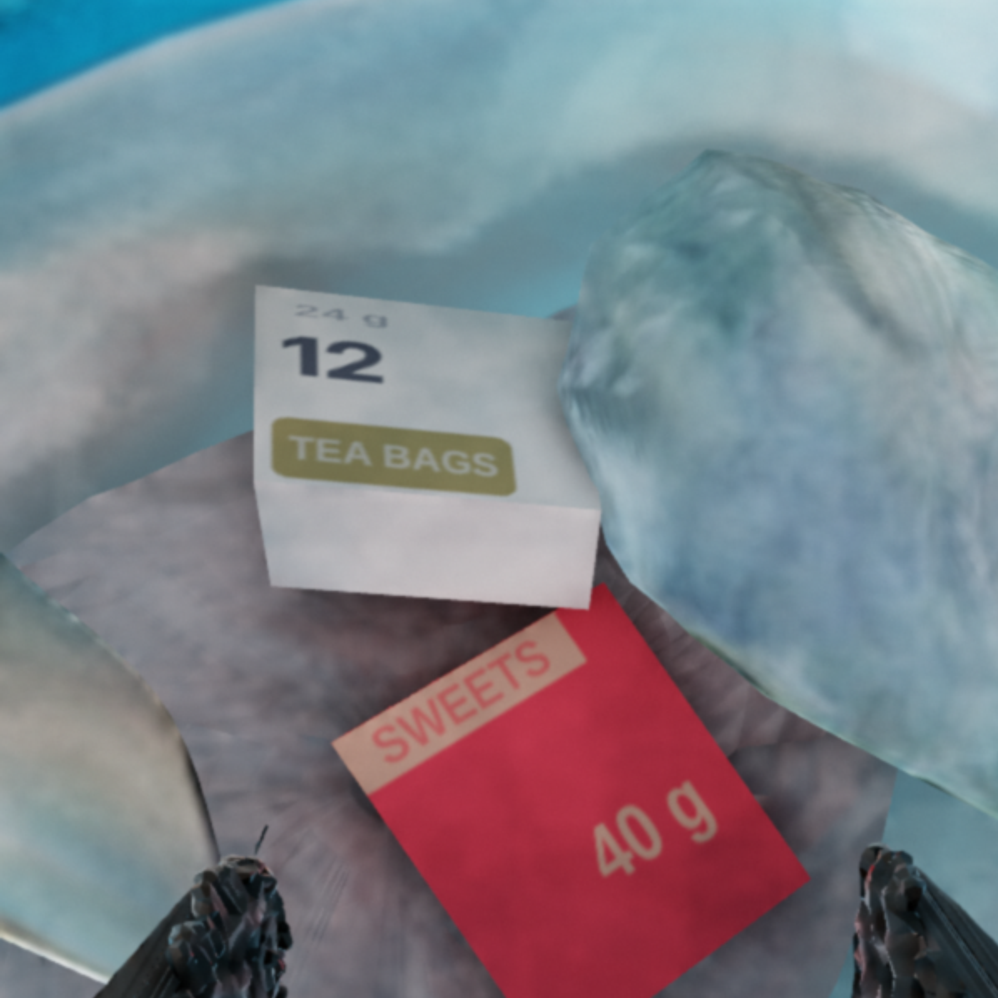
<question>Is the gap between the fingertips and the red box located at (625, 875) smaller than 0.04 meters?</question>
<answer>No.</answer>
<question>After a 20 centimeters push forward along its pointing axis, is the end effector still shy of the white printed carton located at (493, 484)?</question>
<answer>No.</answer>
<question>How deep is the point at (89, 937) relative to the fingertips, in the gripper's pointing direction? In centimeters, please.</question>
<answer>Approximately 2.7 centimeters.</answer>
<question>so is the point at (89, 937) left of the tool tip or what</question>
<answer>Yes.</answer>
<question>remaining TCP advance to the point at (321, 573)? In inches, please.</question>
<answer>It's 3.5 inches.</answer>
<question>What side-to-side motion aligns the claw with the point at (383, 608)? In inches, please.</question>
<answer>My estimate is 1.2 inches left.</answer>
